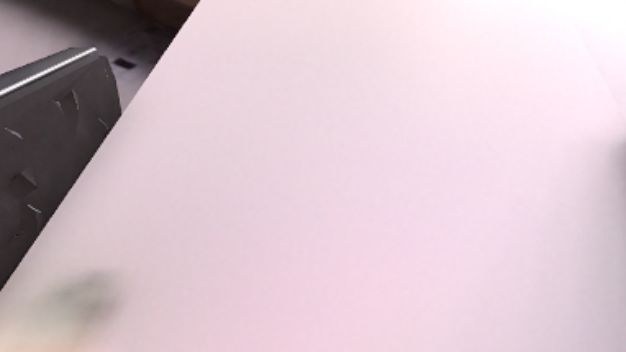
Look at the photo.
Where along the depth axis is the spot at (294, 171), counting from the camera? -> 0.071 meters
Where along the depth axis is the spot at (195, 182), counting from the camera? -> 0.070 meters
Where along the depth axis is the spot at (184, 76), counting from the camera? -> 0.090 meters
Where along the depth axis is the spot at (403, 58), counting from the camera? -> 0.091 meters
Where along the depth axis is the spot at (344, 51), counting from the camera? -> 0.093 meters
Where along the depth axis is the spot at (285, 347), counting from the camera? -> 0.052 meters
